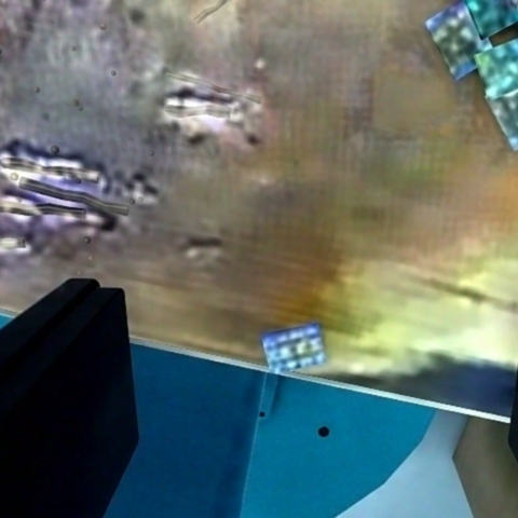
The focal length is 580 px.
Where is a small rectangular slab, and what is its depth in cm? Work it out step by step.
Location: (299, 349)
Edges: (265, 354), (322, 342)
Apparent size = √((322 - 265)² + (354 - 342)²) = 58 px
Physical size ≈ 1.0 cm
Distance = focal length · physical size / apparent size = 580 · 1.0 / 58 = 10.0 cm
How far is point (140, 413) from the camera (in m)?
0.315
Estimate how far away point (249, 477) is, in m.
0.671
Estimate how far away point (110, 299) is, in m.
0.066
